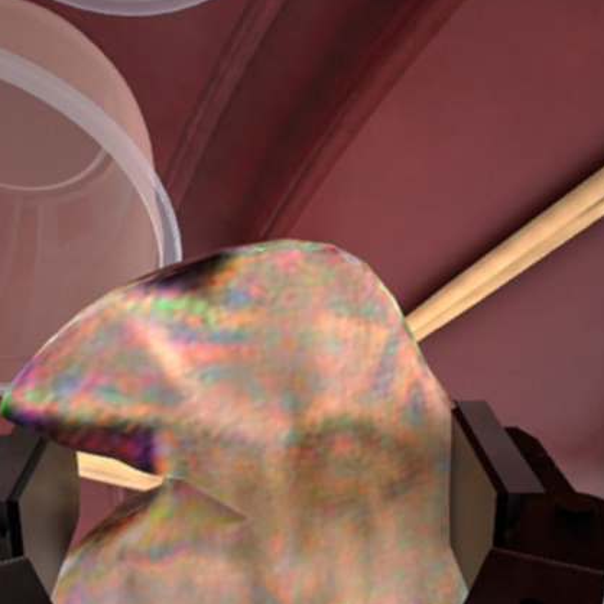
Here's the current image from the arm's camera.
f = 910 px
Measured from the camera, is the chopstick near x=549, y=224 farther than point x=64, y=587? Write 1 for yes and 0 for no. 1
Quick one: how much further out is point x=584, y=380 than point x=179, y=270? 7.2 in
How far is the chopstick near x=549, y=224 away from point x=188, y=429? 6.2 in
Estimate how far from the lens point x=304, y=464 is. 5.6 in
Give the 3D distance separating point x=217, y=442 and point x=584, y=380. 8.3 in
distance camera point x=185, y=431 5.2 in
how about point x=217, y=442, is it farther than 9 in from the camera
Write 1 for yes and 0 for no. 0
